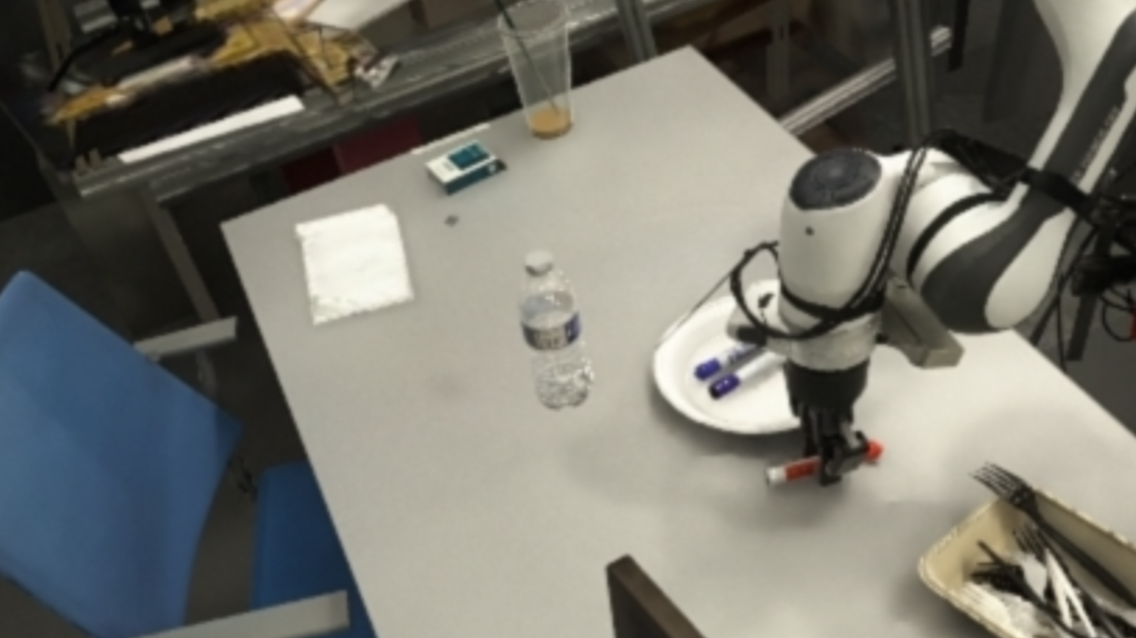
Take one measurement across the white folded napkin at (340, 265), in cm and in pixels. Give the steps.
True size ≈ 13.5 cm
Endpoints: (305, 275), (402, 250)
Size in the image = √((402 − 305)² + (275 − 250)²) = 100 px
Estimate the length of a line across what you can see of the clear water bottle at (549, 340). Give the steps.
True size ≈ 6.0 cm
Endpoints: (526, 345), (581, 334)
Size in the image = √((581 − 526)² + (345 − 334)²) = 56 px
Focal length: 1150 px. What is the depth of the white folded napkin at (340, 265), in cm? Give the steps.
Distance = focal length × true size / size in the image = 1150 × 13.5 / 100 = 155.2 cm
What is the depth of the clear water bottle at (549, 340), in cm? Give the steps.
Distance = focal length × true size / size in the image = 1150 × 6.0 / 56 = 123.2 cm
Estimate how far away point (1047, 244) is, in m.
0.87
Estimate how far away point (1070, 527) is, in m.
1.04
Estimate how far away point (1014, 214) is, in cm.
86.6
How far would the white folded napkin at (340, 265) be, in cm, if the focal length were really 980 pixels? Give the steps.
Distance = focal length × true size / size in the image = 980 × 13.5 / 100 = 132.3 cm
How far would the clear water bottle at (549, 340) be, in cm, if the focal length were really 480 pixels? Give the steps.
Distance = focal length × true size / size in the image = 480 × 6.0 / 56 = 51.4 cm
